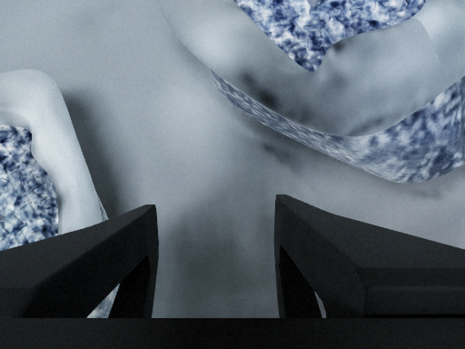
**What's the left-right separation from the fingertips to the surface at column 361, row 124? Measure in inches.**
2.0 inches right

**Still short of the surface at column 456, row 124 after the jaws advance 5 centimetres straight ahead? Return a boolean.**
True

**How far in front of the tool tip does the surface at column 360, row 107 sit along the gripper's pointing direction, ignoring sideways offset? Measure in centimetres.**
6.6 centimetres

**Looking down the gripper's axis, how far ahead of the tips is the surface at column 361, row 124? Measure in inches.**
2.6 inches

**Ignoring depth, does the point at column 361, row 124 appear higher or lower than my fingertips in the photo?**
Higher

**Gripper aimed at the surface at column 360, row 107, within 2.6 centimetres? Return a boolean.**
False

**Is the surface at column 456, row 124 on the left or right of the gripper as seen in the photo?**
Right

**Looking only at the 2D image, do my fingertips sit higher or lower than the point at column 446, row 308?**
Higher

